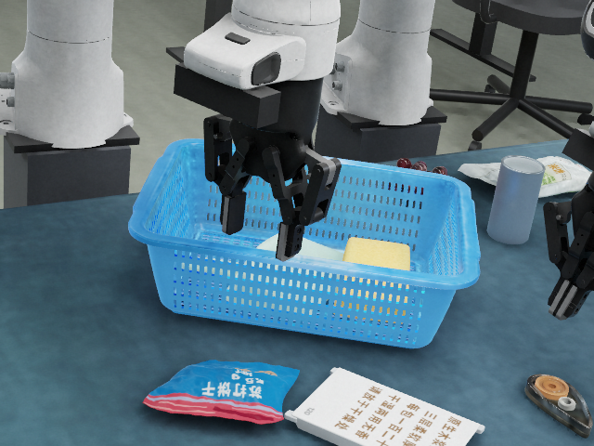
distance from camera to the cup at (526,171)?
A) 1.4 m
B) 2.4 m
A
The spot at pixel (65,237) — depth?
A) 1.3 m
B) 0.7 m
A
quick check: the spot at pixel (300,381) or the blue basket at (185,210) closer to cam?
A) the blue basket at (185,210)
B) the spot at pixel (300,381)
B
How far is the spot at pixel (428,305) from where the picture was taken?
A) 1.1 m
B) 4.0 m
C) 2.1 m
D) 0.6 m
A
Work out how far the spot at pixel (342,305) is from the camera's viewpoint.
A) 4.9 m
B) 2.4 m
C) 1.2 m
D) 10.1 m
C
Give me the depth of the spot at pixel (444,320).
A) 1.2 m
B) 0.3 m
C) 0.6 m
A
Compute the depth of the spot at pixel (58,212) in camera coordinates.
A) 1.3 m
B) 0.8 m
A
